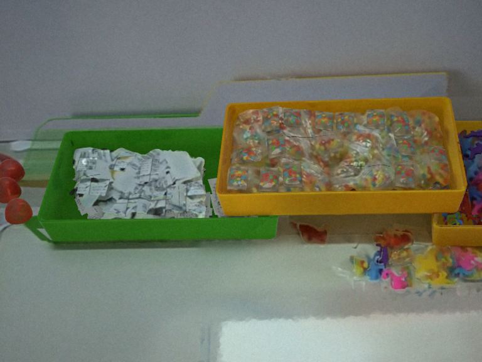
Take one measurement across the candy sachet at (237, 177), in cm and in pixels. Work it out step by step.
True span ≈ 1.8 cm
Opposite edges: (229, 177), (247, 179)
Span in pixels = √((247 − 229)² + (179 − 177)²) = 18 px
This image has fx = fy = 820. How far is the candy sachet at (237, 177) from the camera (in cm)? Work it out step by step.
Distance = focal length × true span / span in pixels = 820 × 1.8 / 18 = 82.0 cm
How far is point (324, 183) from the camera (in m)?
0.814
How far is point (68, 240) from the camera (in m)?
0.858
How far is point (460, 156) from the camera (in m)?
0.806
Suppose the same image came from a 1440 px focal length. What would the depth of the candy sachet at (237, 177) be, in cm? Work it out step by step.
Distance = focal length × true span / span in pixels = 1440 × 1.8 / 18 = 144.0 cm
